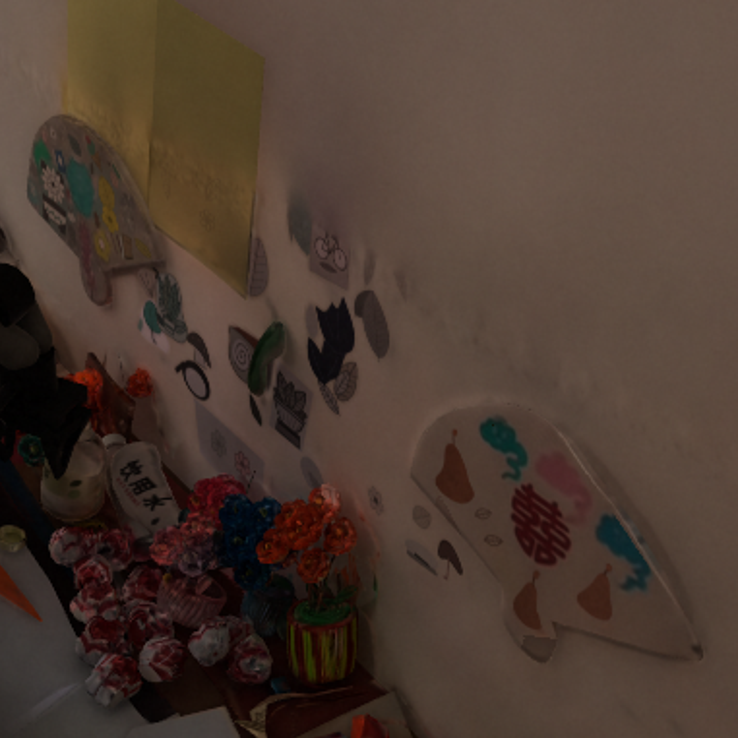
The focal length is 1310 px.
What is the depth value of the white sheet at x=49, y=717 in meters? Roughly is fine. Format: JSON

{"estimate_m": 1.3}

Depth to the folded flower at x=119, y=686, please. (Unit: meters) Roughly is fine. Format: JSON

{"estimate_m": 1.3}

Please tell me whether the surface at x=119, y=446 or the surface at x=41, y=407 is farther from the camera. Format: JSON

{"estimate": "surface at x=119, y=446"}

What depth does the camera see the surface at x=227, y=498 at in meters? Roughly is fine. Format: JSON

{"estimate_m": 1.4}

